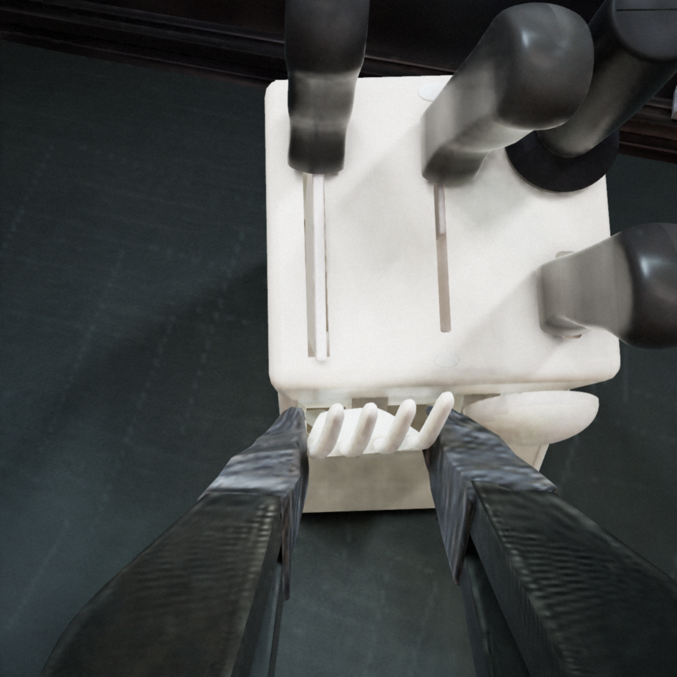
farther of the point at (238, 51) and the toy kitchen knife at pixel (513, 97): the point at (238, 51)
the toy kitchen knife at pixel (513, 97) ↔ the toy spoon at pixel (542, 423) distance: 7.1 centimeters
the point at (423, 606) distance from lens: 23.8 centimeters
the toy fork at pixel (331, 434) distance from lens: 13.0 centimeters
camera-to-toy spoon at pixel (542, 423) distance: 16.2 centimeters
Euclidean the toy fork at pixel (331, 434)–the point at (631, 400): 18.3 centimeters
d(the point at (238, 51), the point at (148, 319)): 15.3 centimeters
